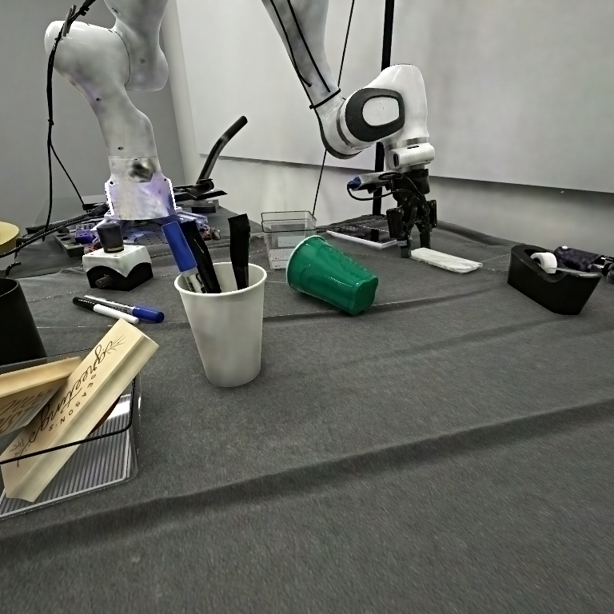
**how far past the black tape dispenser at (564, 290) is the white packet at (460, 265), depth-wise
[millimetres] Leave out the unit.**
171

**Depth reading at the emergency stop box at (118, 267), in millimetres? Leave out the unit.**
577

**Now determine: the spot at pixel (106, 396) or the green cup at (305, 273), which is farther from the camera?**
green cup at (305, 273)

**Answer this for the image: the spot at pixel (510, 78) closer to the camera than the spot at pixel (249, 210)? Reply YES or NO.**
YES

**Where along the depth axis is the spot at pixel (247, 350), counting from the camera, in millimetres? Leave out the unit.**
350

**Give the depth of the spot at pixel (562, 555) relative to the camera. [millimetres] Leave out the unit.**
216

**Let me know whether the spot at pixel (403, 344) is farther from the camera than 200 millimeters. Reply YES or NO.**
YES

